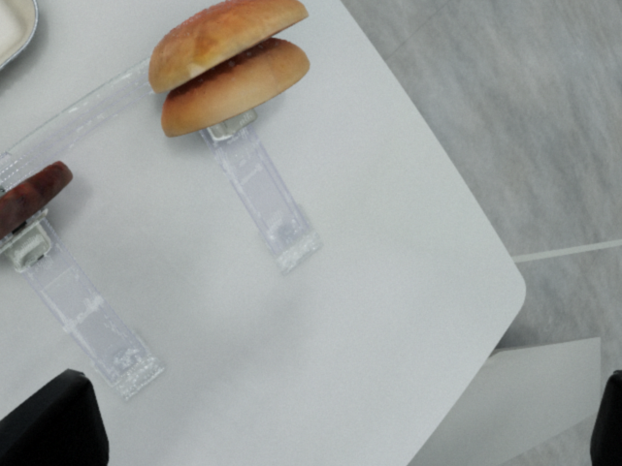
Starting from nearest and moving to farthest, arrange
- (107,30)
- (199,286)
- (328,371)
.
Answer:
(107,30) → (199,286) → (328,371)

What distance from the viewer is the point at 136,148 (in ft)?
1.03

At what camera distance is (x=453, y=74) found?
1.40 metres

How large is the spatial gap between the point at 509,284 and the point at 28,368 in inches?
17.27

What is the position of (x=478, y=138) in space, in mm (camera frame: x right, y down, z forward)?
(507, -287, 1466)

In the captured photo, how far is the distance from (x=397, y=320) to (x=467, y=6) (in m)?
1.30

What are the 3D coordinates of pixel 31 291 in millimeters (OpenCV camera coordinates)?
(-177, 37, 290)

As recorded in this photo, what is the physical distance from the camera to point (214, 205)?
34.2 centimetres

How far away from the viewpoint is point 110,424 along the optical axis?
0.32 meters

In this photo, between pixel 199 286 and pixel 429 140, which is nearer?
pixel 199 286

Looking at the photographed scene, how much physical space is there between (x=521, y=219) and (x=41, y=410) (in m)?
1.69

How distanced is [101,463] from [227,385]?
27.5cm

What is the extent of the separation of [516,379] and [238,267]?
3.446 feet

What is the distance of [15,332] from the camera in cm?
28.6

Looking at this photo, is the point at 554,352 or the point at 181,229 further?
the point at 554,352

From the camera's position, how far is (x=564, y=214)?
5.631ft

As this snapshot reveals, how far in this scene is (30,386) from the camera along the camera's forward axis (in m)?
0.29

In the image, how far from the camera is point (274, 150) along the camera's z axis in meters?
0.36

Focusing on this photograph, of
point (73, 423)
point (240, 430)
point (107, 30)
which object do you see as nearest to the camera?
point (73, 423)

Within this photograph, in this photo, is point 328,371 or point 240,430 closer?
point 240,430

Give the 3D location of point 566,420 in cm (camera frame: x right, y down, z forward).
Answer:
(75.8, 57.0, 132.5)

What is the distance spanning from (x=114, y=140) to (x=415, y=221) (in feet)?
0.82

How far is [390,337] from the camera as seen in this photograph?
425 mm
